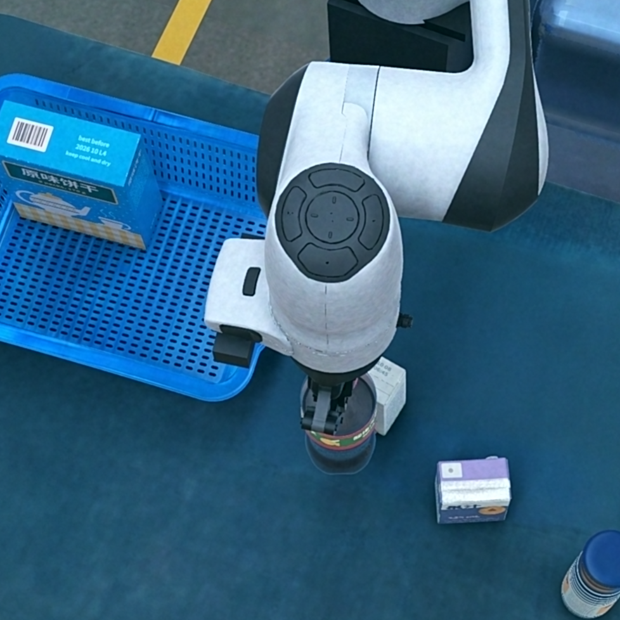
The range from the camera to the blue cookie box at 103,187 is 1.55 metres.
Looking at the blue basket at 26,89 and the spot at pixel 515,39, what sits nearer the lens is the spot at pixel 515,39.
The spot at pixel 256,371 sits 1.64 metres from the camera.
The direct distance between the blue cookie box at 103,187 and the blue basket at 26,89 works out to 0.16 metres.
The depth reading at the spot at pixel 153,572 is 1.58 metres.
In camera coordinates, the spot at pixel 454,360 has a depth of 1.64 metres.
